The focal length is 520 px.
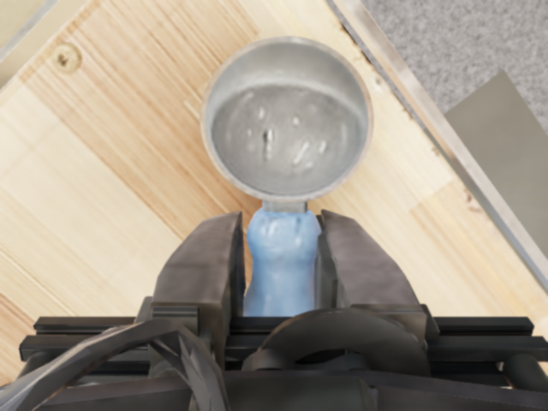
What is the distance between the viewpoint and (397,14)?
701 mm

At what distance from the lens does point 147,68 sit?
0.146 m

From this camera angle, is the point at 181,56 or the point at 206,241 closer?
the point at 206,241

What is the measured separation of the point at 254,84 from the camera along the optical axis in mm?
121

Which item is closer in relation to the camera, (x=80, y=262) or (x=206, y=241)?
(x=206, y=241)

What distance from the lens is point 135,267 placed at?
0.560 ft

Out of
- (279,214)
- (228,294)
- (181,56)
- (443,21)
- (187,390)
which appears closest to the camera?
(187,390)

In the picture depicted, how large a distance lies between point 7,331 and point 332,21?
0.149 m

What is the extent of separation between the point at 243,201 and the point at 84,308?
6.8 centimetres

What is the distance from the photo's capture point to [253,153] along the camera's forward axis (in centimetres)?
12.6

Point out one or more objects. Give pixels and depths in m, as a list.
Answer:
- blue-handled utensil [253, 112]: 0.125 m

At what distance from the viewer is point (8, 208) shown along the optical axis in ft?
0.535

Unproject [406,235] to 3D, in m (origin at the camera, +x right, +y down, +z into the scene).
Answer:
(0.042, 0.010, 0.165)

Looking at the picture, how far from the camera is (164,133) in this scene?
15.3 cm

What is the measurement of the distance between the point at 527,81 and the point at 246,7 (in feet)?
2.319

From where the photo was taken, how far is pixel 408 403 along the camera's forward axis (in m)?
0.080

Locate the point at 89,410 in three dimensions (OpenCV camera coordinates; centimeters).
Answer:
(-2.9, 3.2, 8.1)

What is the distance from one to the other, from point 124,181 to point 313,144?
6.5 cm
